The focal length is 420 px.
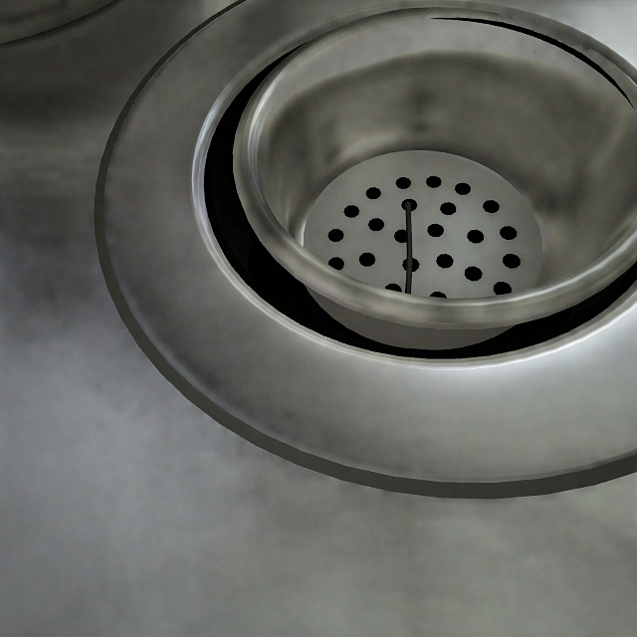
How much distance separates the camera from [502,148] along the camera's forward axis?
0.355 ft

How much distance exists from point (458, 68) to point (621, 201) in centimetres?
5.0

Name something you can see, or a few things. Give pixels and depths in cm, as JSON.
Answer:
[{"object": "basin drain strainer", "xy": [442, 175], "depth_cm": 11.3}]

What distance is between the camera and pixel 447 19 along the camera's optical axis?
0.297ft

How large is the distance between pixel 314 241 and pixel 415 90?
0.149ft

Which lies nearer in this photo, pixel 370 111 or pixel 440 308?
pixel 440 308

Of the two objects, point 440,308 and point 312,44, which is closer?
point 440,308

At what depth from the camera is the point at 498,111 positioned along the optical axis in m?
0.102

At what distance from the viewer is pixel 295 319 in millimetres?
63

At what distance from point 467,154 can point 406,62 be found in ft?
0.098

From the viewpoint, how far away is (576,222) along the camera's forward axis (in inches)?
3.57

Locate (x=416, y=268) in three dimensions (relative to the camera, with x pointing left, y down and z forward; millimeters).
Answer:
(-24, -12, 101)

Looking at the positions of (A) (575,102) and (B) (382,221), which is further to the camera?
(B) (382,221)

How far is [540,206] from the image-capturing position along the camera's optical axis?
104 millimetres

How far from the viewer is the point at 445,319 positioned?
0.198 feet

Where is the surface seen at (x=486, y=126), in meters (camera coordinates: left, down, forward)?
(-0.043, -0.049, 0.107)

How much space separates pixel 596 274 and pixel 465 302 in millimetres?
19

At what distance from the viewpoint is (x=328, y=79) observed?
0.096 metres
